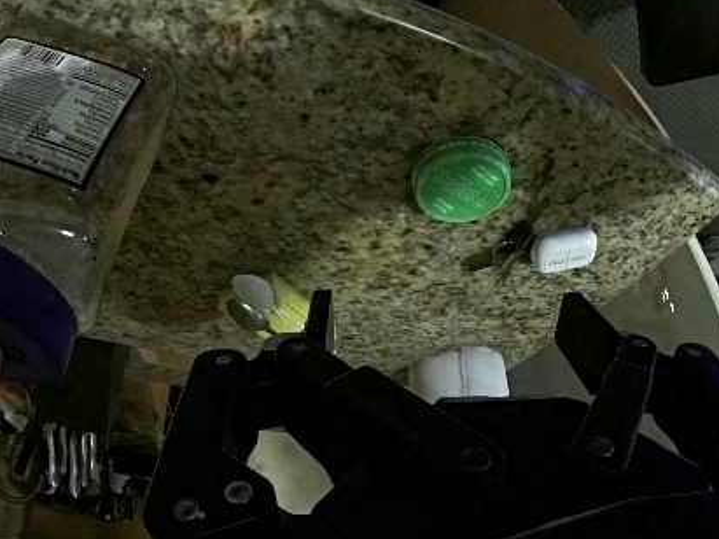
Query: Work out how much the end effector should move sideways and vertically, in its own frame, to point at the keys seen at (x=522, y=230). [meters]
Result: right 0.099 m, then down 0.022 m
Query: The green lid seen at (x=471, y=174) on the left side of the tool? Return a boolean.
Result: false
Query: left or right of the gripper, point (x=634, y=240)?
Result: right
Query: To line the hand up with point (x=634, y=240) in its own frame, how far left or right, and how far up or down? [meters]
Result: right 0.228 m, then down 0.033 m
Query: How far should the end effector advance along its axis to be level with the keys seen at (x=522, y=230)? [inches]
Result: 7.2 in
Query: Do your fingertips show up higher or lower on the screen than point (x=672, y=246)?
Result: lower
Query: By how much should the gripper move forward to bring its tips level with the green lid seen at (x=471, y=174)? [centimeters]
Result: 13.9 cm
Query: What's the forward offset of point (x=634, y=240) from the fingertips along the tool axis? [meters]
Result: 0.202 m
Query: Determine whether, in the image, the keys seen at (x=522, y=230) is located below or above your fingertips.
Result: above
